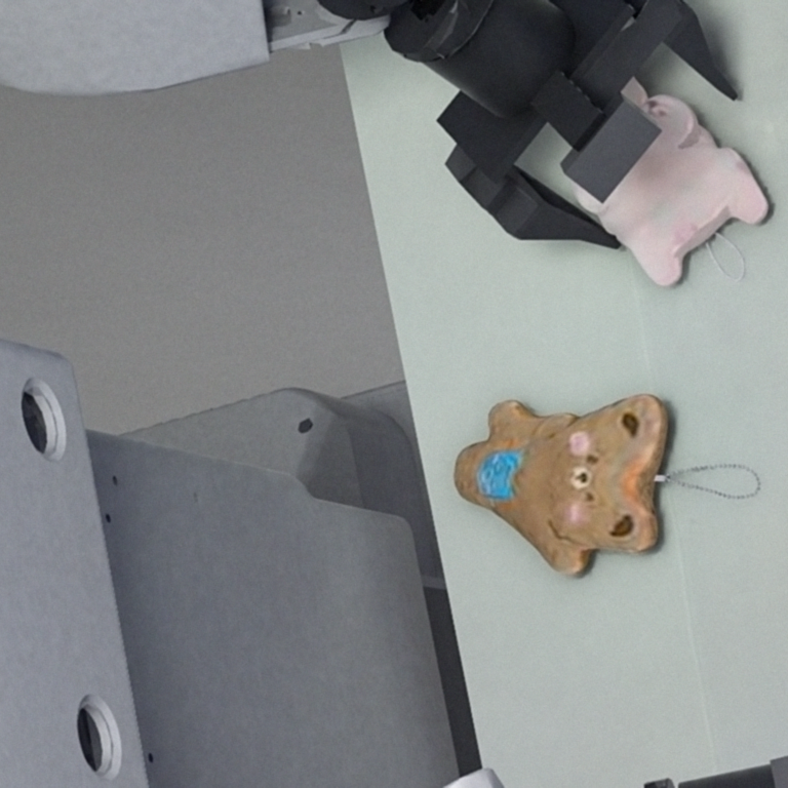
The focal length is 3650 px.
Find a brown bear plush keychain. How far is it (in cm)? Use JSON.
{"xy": [568, 478], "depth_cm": 172.3}
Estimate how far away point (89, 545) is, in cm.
135.8
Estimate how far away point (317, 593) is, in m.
1.698
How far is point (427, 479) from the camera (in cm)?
179.4
